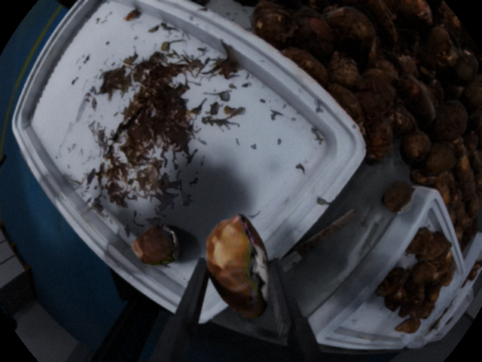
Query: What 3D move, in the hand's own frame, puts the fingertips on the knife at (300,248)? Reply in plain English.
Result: Move the gripper 3.0 inches to the right, 1.7 inches down and 3.7 inches forward.
